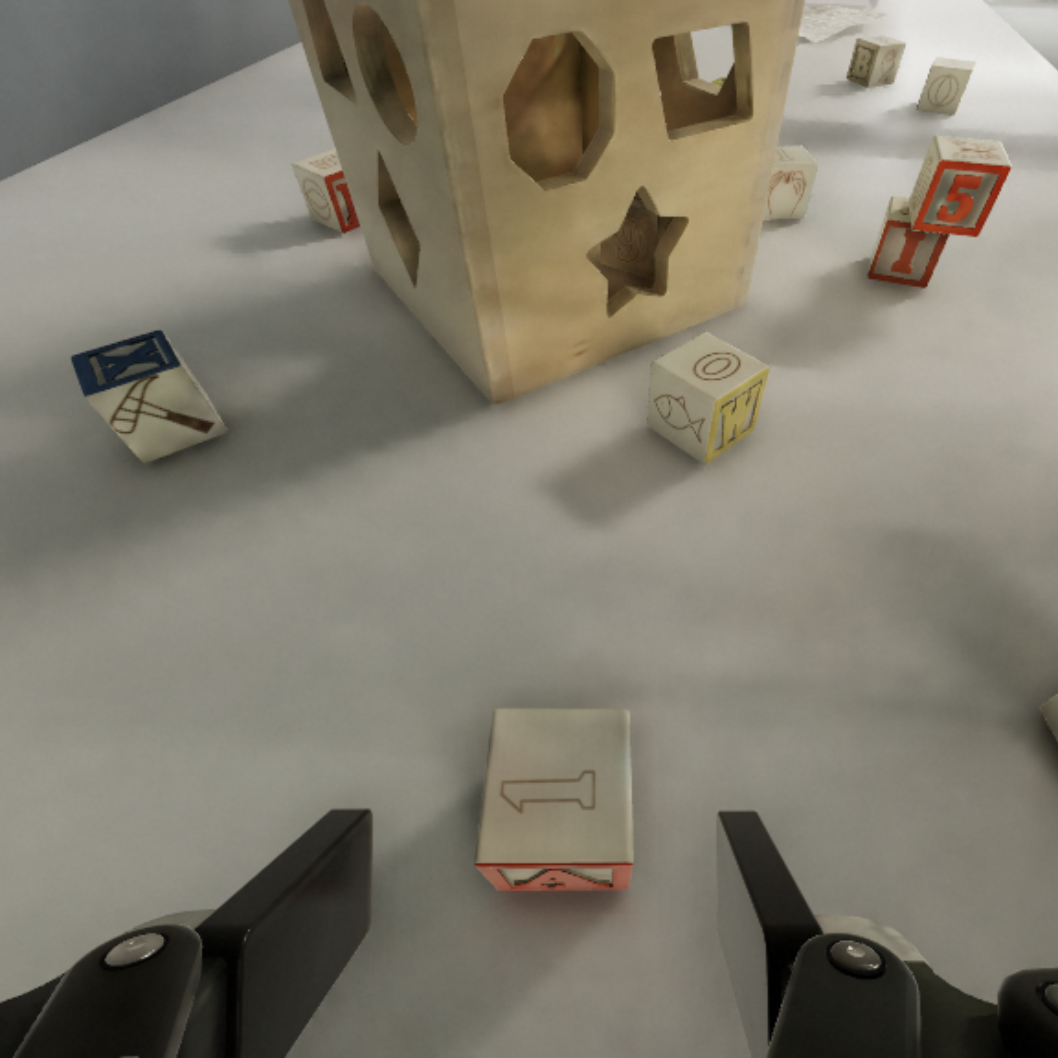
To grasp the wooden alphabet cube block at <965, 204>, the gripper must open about 37 millimeters.
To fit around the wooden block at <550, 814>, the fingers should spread 30 millimeters.
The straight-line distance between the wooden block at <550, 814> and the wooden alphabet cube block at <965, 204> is 302 millimeters.
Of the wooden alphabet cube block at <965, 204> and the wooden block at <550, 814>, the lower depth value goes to the wooden block.
